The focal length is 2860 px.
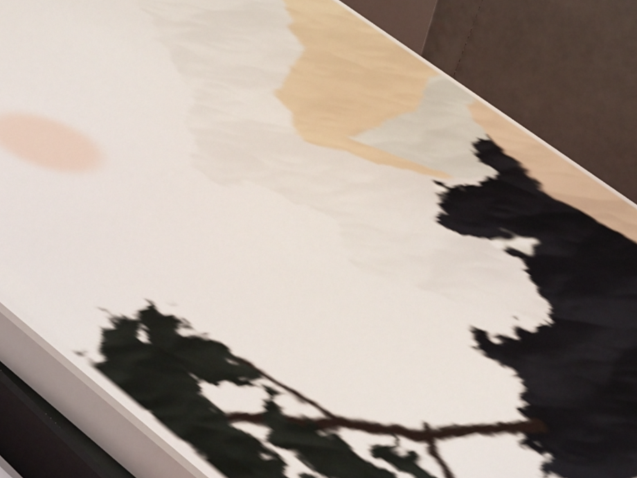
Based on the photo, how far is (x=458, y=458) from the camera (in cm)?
54.2

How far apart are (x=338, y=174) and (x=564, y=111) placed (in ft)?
1.48

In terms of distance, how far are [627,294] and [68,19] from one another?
0.476ft

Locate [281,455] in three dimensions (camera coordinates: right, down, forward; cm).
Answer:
(-0.7, 3.9, 52.1)

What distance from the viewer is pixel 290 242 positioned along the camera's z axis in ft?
1.97

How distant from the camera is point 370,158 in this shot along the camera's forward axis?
655mm

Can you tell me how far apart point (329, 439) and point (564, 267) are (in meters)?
0.12

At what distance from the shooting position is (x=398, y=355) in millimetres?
572

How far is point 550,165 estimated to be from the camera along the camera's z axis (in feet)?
2.26

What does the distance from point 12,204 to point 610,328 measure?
0.14m

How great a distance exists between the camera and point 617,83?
1.07m

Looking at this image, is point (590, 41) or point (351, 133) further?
point (590, 41)

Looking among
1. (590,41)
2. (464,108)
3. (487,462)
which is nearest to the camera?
(487,462)

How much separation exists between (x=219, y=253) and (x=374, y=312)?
3.4cm

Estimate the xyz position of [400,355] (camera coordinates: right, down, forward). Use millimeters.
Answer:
(16, 23, 573)

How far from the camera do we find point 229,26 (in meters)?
0.70

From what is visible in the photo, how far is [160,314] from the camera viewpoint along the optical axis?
55.3 centimetres

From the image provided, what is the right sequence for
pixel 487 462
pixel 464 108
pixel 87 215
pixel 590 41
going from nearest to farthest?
1. pixel 487 462
2. pixel 87 215
3. pixel 464 108
4. pixel 590 41

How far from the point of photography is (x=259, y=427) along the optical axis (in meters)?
0.53

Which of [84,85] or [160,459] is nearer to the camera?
[160,459]

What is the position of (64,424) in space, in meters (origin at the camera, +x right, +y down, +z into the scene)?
(-0.047, 0.034, 0.524)

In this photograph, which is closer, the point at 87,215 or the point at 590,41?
the point at 87,215

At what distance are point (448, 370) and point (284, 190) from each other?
0.07 meters
